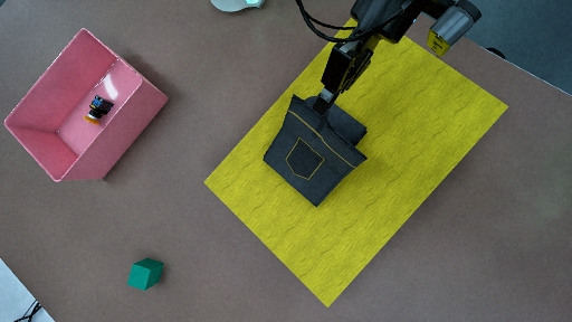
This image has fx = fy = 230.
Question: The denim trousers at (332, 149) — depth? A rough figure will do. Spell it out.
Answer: thirty-eight centimetres

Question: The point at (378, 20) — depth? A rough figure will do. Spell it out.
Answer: twenty-six centimetres

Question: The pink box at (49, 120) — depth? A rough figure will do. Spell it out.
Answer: sixty-four centimetres

